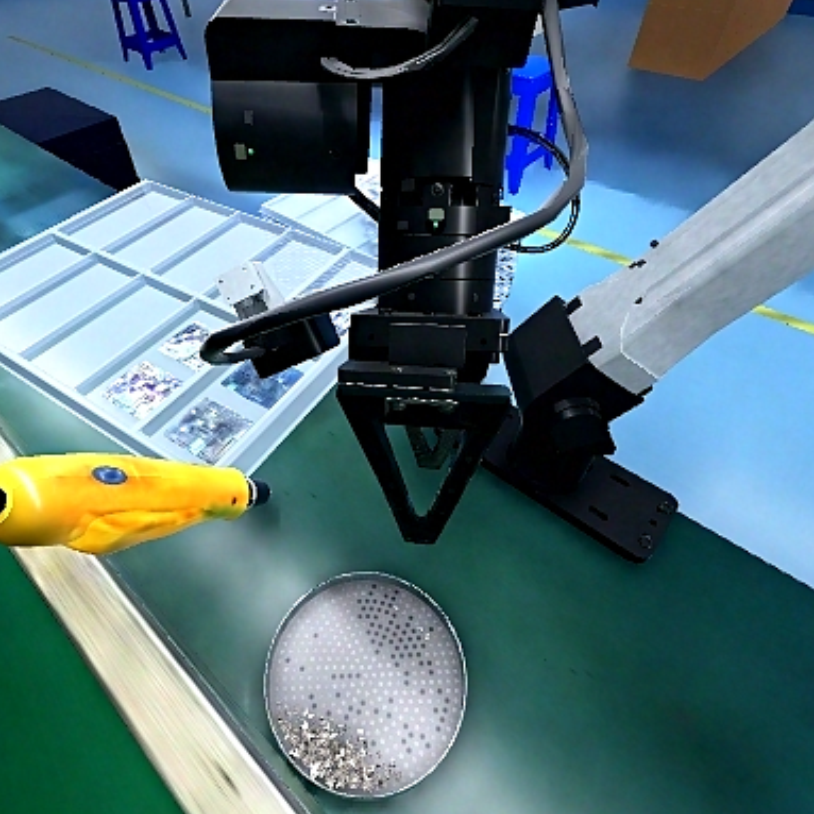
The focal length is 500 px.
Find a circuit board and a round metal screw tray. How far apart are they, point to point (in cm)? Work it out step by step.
Circuit board: at (205, 419), depth ≈ 48.2 cm
Round metal screw tray: at (360, 668), depth ≈ 33.1 cm
Gap in the image plane ≈ 21.9 cm
Depth gap = 48.2 - 33.1 = 15.1 cm
Total distance = √(gap in the image plane² + depth gap²) = √(21.9² + 15.1²) = 26.6 cm
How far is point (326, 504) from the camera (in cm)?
42.6
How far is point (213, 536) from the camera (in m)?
0.410
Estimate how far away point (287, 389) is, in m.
0.505
